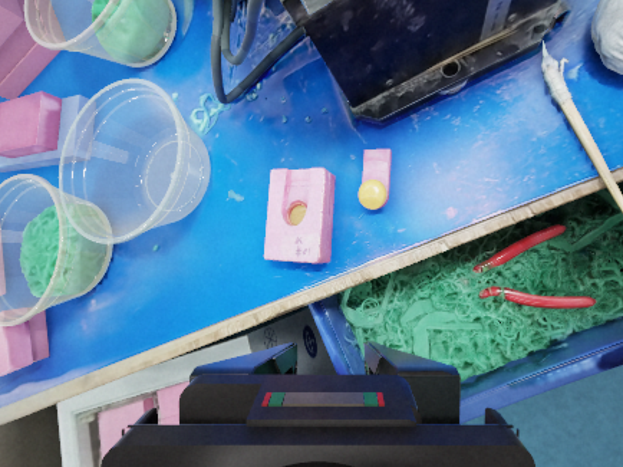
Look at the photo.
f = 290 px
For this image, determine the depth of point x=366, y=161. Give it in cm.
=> 22.0 centimeters.
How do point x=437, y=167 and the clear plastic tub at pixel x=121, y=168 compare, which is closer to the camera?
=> Point x=437, y=167.
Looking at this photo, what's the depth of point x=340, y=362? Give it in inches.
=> 11.5 inches.
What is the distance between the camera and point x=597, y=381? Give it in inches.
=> 27.6 inches.
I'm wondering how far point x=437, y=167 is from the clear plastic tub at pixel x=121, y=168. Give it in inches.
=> 11.8 inches.
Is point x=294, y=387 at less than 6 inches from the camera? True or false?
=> True.
